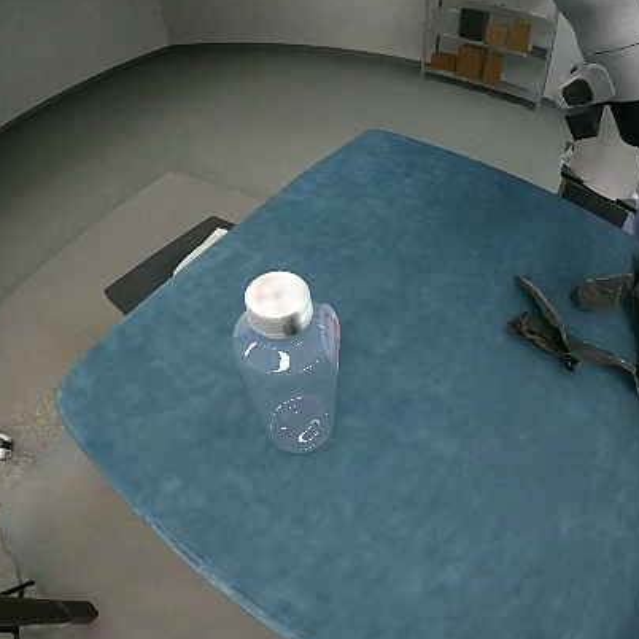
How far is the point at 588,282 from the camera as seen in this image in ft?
1.348

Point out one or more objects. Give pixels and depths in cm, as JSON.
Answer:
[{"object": "clear water bottle", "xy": [280, 383], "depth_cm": 19.1}]

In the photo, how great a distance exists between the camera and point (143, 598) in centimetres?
78.0

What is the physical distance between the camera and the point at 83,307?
1.442 metres

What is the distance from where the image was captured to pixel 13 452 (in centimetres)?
100.7

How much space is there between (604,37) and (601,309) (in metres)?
0.318

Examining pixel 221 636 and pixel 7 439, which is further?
pixel 7 439

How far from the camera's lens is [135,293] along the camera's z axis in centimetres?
99.5

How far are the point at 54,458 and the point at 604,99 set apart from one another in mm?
1535

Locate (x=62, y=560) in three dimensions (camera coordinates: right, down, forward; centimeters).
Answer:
(-76.0, 73.2, 81.4)

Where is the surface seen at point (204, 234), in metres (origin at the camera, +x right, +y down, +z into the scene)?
(-0.358, -0.267, 1.146)

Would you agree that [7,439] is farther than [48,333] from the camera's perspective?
No

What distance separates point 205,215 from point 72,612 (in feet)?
5.688

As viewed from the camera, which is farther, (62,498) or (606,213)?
(62,498)

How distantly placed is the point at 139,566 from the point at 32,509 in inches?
17.47

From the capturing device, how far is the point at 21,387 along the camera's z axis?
3.897ft

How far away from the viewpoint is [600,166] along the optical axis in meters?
0.542

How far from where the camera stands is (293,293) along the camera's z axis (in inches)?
6.95
